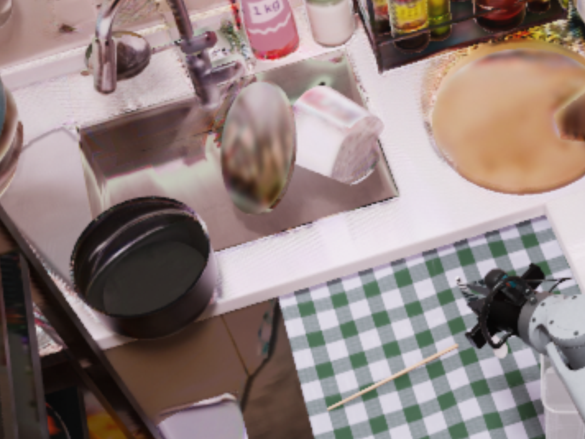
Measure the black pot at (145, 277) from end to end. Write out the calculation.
True span ≈ 24.9 cm
Opposite edges: (113, 205), (177, 332)
Span in the image = √((177 - 113)² + (332 - 205)²) = 142 px
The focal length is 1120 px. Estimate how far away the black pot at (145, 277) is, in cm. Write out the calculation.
Distance from the camera = focal length · true span / span in the image = 1120 · 24.9 / 142 = 196.4 cm
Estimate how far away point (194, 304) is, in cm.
183.8
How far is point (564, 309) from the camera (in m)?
1.39
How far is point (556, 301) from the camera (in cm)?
142.4
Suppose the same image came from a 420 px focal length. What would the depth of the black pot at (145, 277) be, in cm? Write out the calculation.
Distance from the camera = focal length · true span / span in the image = 420 · 24.9 / 142 = 73.6 cm
